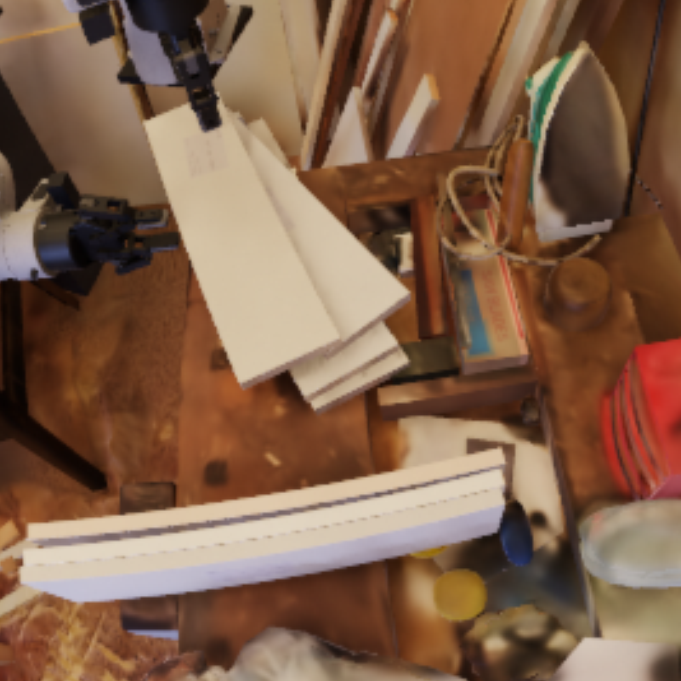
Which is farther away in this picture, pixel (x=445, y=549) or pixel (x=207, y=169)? pixel (x=207, y=169)
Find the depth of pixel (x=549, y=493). 706 mm
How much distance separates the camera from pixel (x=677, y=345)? 587 mm
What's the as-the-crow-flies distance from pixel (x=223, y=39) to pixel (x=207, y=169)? 338 mm
